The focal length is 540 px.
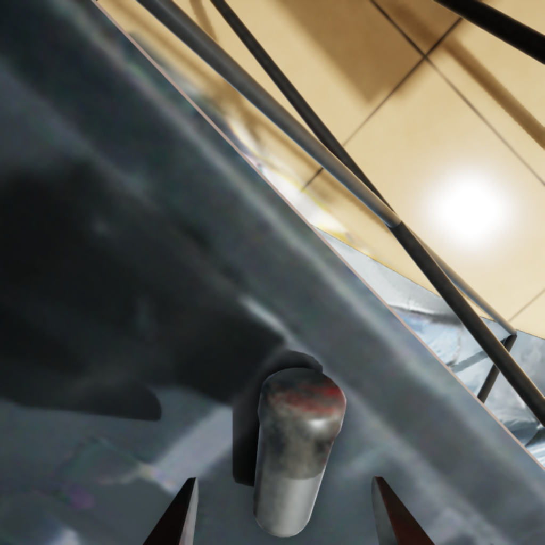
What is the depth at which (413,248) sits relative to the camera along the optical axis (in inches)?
14.21

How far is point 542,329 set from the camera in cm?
67.7

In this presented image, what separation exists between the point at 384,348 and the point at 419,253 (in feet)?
0.807

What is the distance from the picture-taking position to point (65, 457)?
13.6 cm

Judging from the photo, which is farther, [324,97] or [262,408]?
[324,97]

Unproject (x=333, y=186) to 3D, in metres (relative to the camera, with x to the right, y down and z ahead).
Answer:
(0.070, -0.098, 0.620)

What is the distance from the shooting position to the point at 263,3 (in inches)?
21.99

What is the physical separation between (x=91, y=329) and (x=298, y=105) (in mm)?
338

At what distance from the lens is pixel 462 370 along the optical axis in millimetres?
683

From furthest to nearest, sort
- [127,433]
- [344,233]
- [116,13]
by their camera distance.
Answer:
[344,233] > [116,13] > [127,433]

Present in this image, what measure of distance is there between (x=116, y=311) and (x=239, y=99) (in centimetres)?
50.7

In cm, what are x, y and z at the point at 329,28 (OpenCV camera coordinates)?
(6.0, -25.4, 56.6)

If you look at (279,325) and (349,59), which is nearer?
(279,325)

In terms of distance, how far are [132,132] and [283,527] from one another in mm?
93

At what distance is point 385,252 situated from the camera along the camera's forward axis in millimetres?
645

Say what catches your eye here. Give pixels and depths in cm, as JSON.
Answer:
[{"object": "dark grey cap", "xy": [303, 441], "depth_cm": 11.1}]

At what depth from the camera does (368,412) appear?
131 millimetres

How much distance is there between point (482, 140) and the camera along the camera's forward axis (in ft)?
1.976
